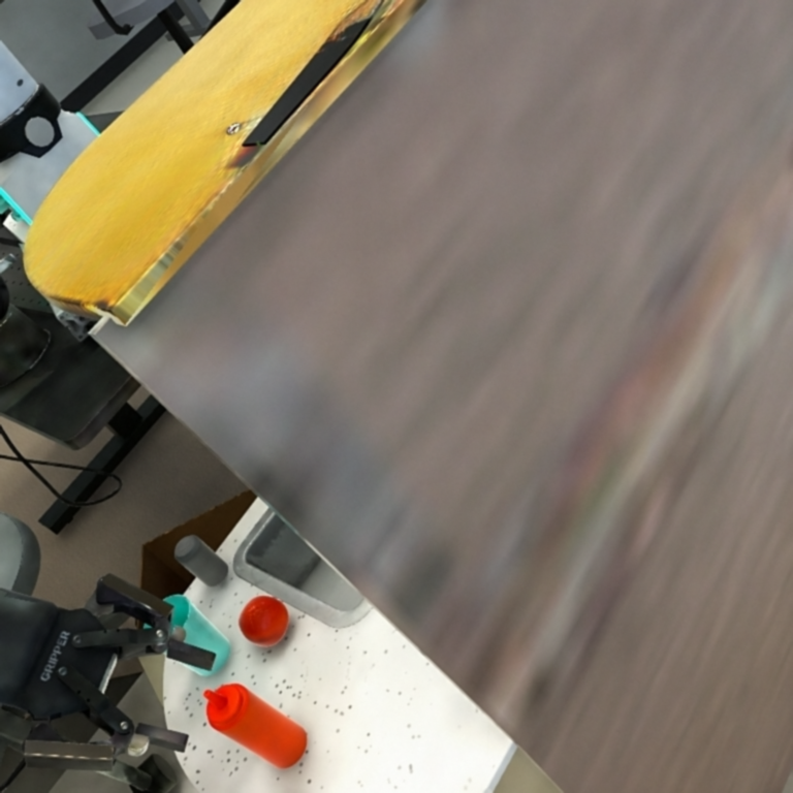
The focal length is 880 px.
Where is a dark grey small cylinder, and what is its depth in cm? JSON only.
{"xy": [184, 554], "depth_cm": 80.6}
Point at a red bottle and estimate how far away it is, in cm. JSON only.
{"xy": [239, 707], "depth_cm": 61.3}
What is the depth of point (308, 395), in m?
0.413
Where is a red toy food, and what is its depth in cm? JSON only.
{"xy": [271, 624], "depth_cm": 74.1}
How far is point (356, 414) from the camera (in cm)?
43.7
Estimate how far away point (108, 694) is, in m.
1.629
